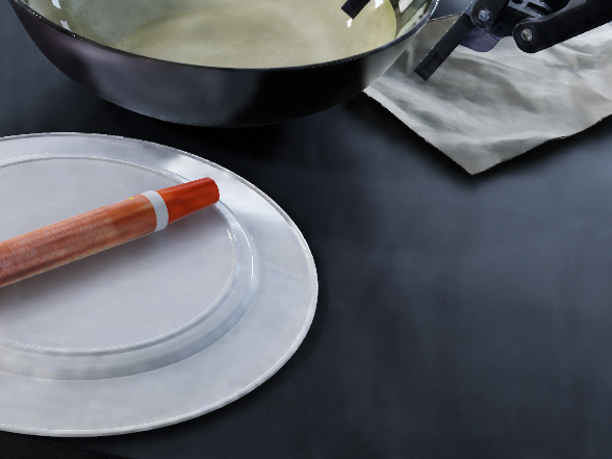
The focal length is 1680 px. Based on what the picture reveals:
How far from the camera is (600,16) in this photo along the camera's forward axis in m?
0.66

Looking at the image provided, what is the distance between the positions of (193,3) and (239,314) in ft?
0.78

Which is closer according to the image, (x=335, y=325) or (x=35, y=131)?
(x=335, y=325)

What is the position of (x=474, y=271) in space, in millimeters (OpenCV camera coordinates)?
(69, 17, 685)

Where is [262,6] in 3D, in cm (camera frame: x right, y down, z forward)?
(-2.1, -10.9, 82.1)

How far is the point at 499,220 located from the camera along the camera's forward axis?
2.351 feet

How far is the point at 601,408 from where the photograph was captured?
24.55 inches

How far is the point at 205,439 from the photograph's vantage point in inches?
23.15

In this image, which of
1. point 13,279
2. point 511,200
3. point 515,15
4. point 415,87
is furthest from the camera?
point 415,87

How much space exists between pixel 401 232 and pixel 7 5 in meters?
0.25

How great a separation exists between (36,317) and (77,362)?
2.8 cm

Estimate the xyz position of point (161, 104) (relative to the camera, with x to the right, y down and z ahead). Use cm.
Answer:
(-6.0, -5.2, 69.8)

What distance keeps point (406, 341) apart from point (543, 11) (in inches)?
6.01

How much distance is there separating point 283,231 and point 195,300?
0.07m

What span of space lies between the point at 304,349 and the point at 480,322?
0.07 metres

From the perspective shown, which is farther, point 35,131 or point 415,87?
point 415,87

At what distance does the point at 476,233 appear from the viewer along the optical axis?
0.71 m

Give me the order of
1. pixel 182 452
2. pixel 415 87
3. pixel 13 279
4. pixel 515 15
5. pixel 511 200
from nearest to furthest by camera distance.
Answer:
pixel 182 452 → pixel 13 279 → pixel 515 15 → pixel 511 200 → pixel 415 87

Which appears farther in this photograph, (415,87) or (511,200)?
(415,87)

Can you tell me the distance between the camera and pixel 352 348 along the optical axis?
0.64 meters

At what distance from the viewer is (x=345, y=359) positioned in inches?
24.85

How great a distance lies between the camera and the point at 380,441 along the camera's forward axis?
1.957 ft

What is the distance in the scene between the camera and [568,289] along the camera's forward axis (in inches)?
26.83
